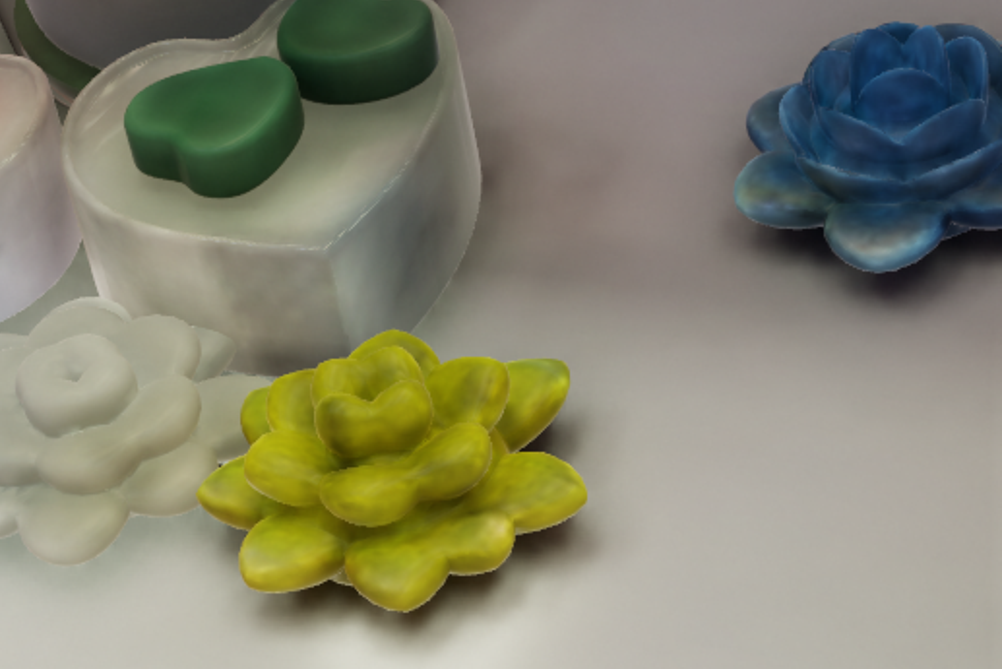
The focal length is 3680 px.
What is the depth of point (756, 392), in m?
0.361
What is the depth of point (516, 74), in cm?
40.8
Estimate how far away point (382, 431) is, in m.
0.343
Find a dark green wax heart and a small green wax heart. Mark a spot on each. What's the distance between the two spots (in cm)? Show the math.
Dark green wax heart: pixel (386, 47), depth ≈ 37.2 cm
Small green wax heart: pixel (260, 113), depth ≈ 36.8 cm
Difference in the image plane ≈ 1.5 cm
Depth difference = 37.2 − 36.8 = 0.4 cm
Distance = √(difference in the image plane² + depth difference²) = √(1.5² + 0.4²) = 1.6 cm
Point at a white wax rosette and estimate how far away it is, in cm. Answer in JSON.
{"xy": [37, 460], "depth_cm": 36.0}
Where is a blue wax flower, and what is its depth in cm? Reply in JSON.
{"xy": [911, 150], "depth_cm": 36.5}
